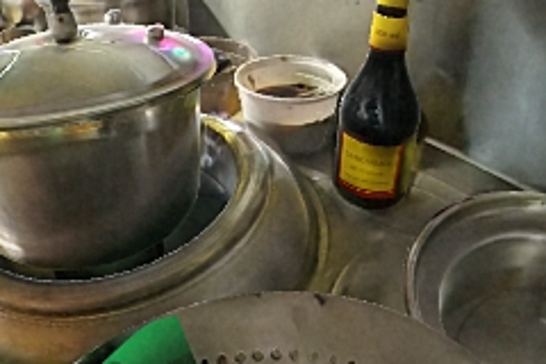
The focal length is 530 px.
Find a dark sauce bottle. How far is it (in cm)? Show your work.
Location: (367, 103)
Opposite edges: (341, 100), (420, 115)
Size in the image = √((420 − 341)² + (115 − 100)²) = 80 px
Real size ≈ 8.5 cm
Depth = focal length × real size / size in the image = 530 × 8.5 / 80 = 56.3 cm
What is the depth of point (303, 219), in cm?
54.7
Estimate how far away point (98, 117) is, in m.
0.356
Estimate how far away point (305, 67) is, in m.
0.718
